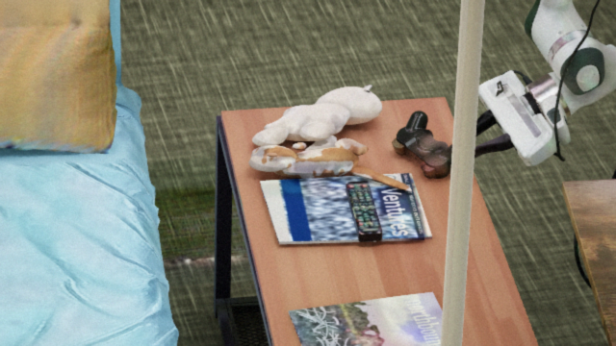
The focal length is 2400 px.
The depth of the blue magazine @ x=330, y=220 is 4.31 m.
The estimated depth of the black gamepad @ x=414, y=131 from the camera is 4.50 m.
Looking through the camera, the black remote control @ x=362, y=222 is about 4.27 m away.
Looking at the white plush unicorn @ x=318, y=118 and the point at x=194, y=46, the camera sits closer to the white plush unicorn @ x=318, y=118.
